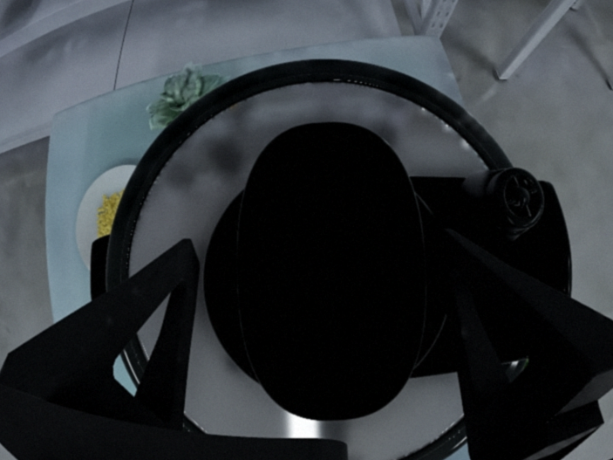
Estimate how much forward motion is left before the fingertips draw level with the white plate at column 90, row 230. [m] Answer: Still 0.212 metres.
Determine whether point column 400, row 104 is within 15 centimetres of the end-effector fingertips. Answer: yes
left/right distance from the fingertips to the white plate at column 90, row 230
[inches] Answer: 11.7 inches to the left, more or less.
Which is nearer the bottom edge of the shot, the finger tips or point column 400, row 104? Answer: The finger tips are nearer the bottom of the shot than point column 400, row 104.
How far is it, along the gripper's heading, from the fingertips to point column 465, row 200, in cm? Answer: 2.2 centimetres more.
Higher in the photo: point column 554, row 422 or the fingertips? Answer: In the photo, the fingertips appear higher than point column 554, row 422.
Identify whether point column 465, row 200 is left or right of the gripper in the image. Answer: Going by the photo, right.
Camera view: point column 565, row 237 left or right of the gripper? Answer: Looks like right.
